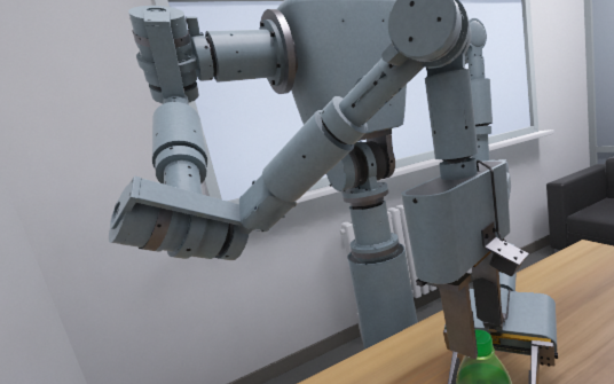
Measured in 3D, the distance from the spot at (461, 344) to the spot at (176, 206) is 335 mm.
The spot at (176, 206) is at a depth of 390 mm.
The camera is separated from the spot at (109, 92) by 1496 mm.
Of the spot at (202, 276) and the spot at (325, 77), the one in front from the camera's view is the spot at (325, 77).
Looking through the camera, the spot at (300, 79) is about 750 mm away.
